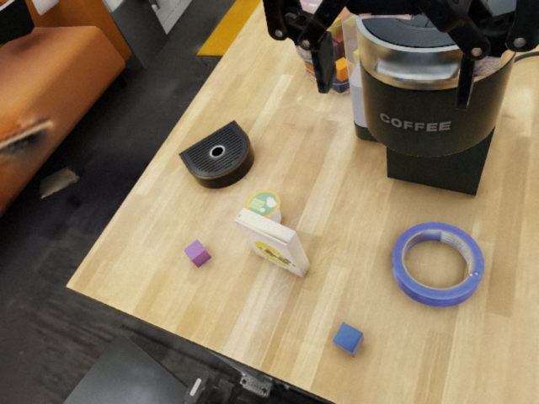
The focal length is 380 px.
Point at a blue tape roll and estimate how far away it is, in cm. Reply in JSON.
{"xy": [410, 236], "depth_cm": 48.8}
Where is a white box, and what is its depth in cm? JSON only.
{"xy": [292, 257], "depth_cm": 47.1}
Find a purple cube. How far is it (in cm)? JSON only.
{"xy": [194, 253], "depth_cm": 56.2}
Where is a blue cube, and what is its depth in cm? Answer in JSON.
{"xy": [353, 336], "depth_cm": 43.8}
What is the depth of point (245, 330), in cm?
50.3
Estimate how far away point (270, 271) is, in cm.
54.2
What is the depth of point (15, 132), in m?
1.649
